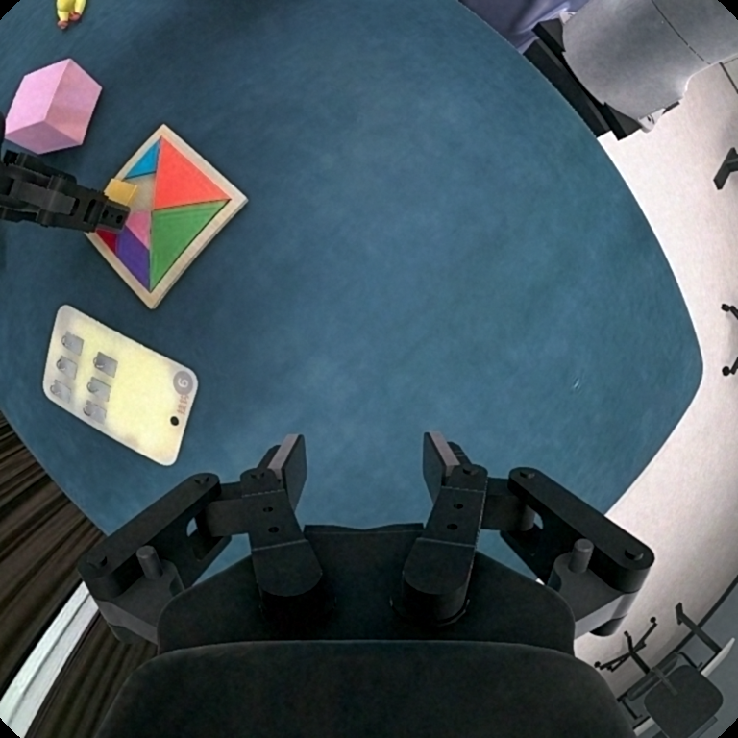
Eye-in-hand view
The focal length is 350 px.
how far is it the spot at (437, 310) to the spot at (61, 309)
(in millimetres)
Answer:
353
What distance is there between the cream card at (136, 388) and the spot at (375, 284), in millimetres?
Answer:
227
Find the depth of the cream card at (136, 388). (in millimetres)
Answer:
263
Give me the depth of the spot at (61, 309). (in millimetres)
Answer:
239
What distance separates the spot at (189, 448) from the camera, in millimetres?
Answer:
279
